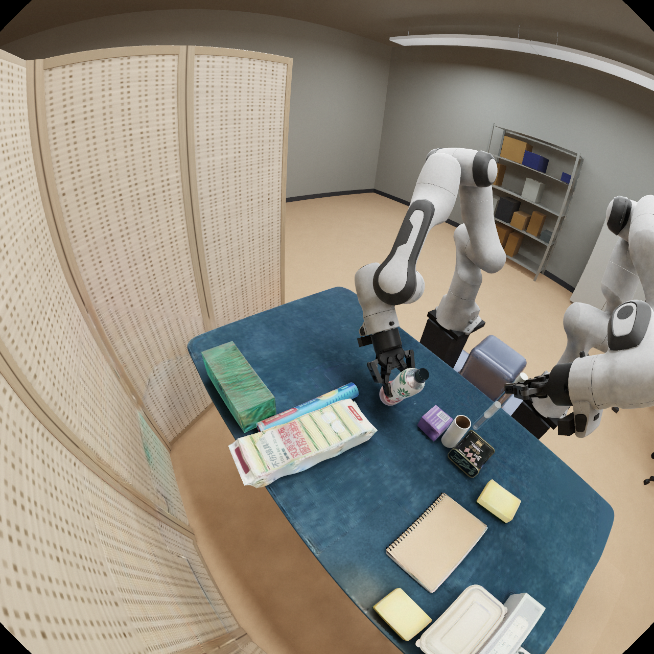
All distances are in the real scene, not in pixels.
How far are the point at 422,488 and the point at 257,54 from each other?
1.545 m

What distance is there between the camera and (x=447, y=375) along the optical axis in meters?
0.944

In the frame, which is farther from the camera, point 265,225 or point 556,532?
point 265,225

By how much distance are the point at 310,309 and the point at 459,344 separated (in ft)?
2.052

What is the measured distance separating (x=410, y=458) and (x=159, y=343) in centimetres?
103.2

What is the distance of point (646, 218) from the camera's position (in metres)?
0.322

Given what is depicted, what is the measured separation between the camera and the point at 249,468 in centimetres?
59.5

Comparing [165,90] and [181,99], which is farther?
[181,99]

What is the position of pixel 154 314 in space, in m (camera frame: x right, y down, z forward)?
(-0.673, -0.047, 1.050)

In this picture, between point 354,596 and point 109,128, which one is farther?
point 109,128

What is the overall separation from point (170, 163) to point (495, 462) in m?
1.372

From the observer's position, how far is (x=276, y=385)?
2.842ft

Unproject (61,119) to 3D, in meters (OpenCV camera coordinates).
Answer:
(-0.713, -0.556, 0.449)

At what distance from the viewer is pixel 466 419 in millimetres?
703

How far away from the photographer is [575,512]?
53.9cm

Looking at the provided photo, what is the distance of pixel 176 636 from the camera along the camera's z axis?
0.341m

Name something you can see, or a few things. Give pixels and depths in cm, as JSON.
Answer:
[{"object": "brown spiral notebook", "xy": [433, 542], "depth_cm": 52.2}, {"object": "green box", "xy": [224, 369], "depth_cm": 77.1}, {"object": "black meat tin", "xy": [470, 462], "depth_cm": 64.8}]

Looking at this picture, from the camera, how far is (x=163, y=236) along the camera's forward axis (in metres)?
0.952
